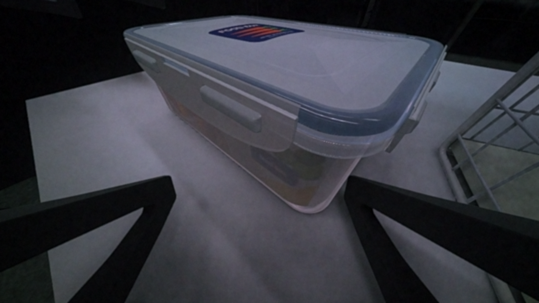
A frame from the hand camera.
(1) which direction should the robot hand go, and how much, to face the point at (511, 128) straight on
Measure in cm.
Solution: 12.9 centimetres to the right and 2.8 centimetres up
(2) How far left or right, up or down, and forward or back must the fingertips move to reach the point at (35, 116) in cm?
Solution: 23.0 centimetres to the left, 1.9 centimetres up and 9.1 centimetres forward
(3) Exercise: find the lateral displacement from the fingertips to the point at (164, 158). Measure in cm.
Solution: 7.5 centimetres to the left
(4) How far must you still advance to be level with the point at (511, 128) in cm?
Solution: Around 1.0 centimetres
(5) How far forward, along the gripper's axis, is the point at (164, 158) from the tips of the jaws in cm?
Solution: Around 4.0 centimetres
